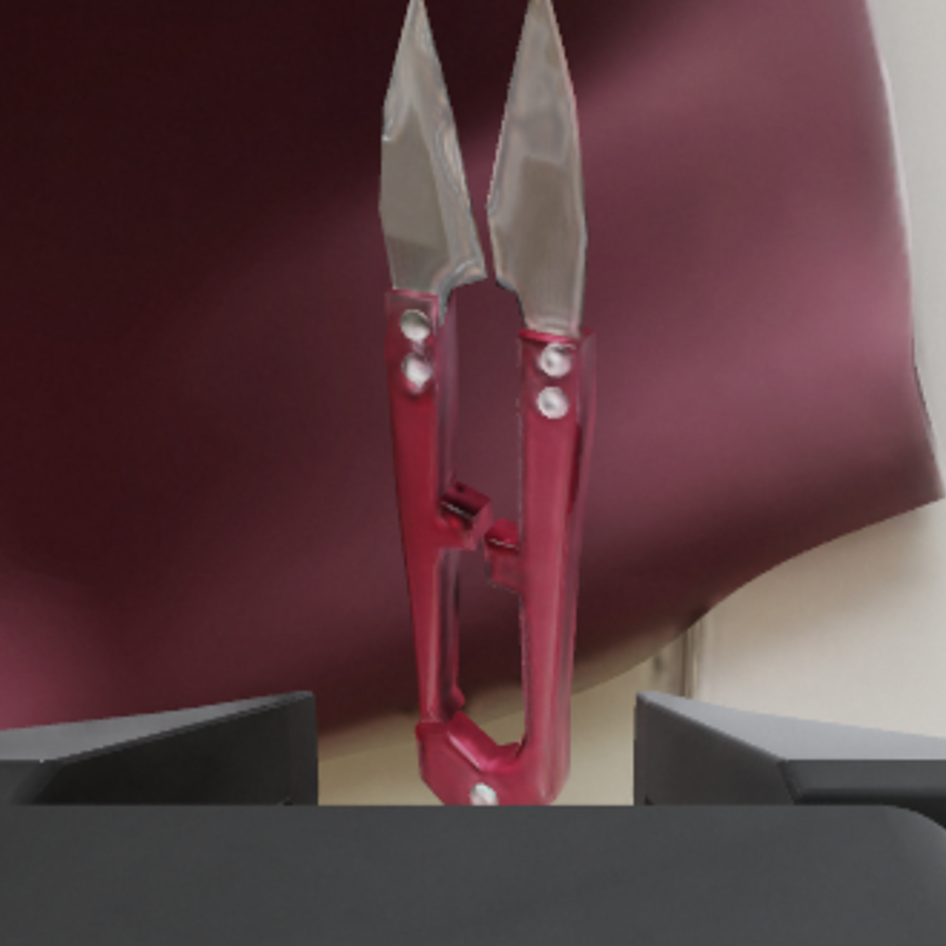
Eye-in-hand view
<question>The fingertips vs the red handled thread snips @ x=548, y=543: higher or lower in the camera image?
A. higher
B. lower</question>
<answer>B</answer>
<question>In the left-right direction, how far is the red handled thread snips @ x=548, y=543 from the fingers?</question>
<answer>right: 8mm</answer>
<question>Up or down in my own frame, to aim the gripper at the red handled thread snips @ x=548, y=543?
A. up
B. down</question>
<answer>A</answer>
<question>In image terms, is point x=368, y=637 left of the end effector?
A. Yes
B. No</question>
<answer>A</answer>
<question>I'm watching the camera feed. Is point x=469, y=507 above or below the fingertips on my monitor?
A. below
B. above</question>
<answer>B</answer>
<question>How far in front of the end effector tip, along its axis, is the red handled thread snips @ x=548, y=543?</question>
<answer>9mm</answer>
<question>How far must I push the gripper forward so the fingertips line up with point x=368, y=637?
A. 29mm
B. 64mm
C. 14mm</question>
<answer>A</answer>
